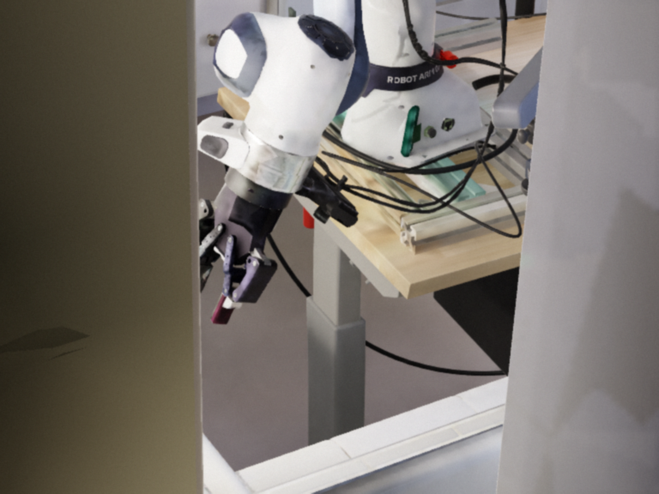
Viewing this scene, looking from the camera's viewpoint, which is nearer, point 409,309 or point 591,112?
point 591,112

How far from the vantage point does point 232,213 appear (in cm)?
190.6

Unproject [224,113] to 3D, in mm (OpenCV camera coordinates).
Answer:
(-163, -207, 2714)

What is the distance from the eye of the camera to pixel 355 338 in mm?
2648

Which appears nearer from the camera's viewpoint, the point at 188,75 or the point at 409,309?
the point at 188,75

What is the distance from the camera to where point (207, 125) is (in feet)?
6.244

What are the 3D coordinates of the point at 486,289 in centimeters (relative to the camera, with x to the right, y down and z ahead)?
(24.4, 6.6, 270.3)

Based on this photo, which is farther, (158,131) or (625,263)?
(625,263)

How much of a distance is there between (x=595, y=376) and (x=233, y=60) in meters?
1.101

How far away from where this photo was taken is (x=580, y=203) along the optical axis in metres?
0.827

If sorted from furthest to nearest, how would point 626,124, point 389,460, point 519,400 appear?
point 389,460, point 519,400, point 626,124

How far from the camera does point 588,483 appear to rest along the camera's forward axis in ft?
2.905

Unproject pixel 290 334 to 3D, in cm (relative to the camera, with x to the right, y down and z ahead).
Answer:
(-7.9, 17.9, 355.6)

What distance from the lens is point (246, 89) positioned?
74.21 inches

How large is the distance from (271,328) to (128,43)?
2883mm

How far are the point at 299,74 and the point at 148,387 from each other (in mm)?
1065

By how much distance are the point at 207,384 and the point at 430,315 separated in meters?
0.514

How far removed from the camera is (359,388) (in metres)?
2.707

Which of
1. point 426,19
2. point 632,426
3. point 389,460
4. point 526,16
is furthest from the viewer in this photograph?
point 526,16

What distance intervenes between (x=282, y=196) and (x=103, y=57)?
1205 millimetres

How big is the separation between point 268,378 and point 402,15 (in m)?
1.249

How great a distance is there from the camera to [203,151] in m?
1.892

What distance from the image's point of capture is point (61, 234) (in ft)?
2.392
